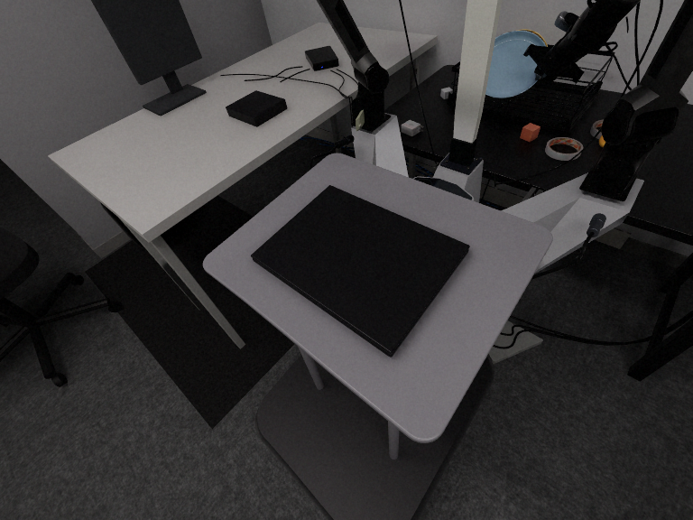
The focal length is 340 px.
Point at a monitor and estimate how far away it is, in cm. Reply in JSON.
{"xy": [166, 41], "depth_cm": 122.9}
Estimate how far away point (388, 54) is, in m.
1.363
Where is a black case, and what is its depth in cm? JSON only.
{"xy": [267, 104], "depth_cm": 112.3}
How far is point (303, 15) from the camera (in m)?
1.845
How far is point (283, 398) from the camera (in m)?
1.088
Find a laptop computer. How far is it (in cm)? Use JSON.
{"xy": [369, 286], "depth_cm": 52.4}
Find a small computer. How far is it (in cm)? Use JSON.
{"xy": [328, 61], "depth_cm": 132.7}
